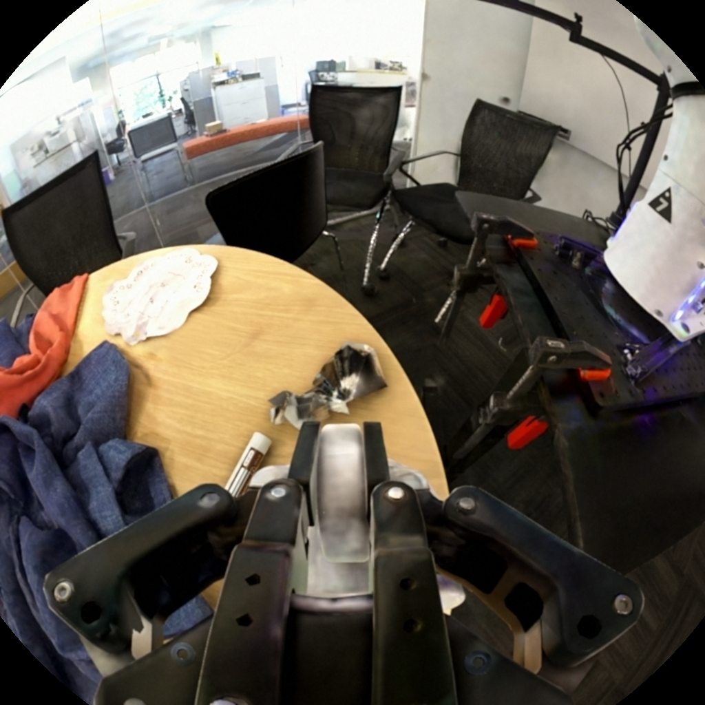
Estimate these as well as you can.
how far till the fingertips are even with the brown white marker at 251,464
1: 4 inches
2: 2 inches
1
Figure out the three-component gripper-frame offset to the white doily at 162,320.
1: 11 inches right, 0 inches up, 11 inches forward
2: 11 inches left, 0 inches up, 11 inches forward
2
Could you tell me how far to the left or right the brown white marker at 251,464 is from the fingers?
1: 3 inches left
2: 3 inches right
1
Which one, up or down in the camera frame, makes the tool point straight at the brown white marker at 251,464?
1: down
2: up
1
